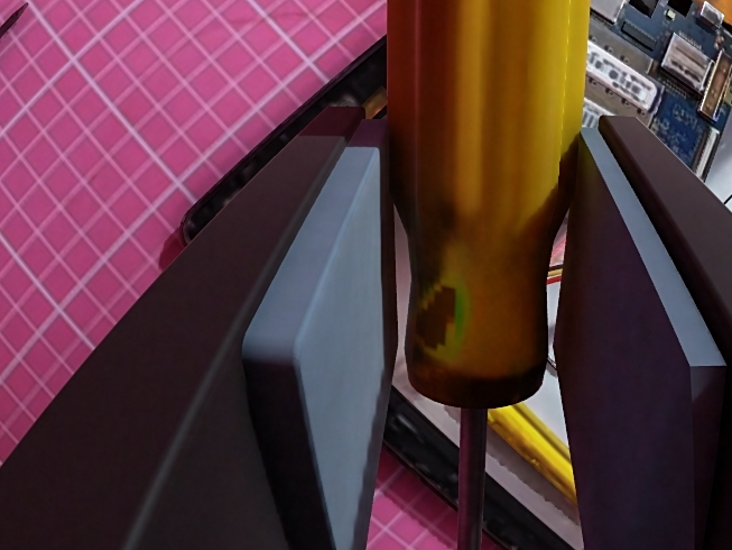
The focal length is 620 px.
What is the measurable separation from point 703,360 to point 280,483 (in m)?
0.02

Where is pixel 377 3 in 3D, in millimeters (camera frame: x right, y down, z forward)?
(1, -79, 170)

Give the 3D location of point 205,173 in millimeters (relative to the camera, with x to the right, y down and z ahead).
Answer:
(-45, -27, 167)

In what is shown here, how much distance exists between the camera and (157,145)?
0.17 metres

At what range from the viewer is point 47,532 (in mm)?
19

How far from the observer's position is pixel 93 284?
0.16 metres

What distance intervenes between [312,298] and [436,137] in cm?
2.5

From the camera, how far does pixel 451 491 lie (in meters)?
0.17

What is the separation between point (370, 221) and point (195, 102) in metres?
0.13

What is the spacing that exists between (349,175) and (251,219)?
0.01 m

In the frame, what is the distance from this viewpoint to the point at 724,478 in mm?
26

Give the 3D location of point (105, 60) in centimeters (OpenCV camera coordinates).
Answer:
(-7.8, -6.0, 16.2)

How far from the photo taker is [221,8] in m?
0.17

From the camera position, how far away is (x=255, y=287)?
0.03m

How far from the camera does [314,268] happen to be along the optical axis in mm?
36

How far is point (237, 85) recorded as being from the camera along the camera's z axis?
167 mm

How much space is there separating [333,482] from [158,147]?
0.15 meters
